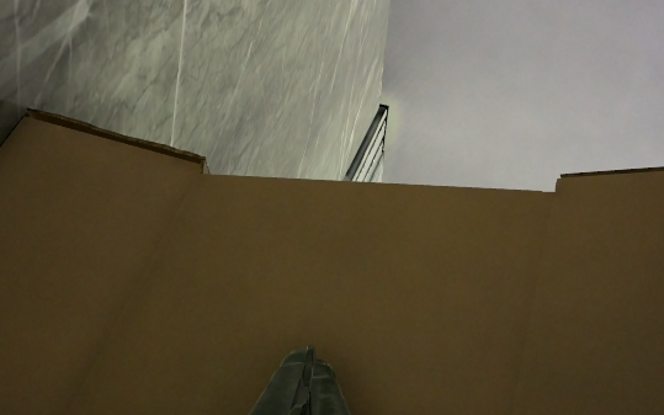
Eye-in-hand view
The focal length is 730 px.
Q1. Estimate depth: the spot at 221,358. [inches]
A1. Approximately 6.6 in

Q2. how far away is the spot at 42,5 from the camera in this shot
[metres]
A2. Approximately 0.221 m

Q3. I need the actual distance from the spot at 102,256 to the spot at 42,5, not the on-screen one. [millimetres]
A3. Approximately 83 mm

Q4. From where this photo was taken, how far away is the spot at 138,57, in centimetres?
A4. Approximately 28.3 cm

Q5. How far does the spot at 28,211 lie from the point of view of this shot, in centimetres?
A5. Approximately 20.4 cm

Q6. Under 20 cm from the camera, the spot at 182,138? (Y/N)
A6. N

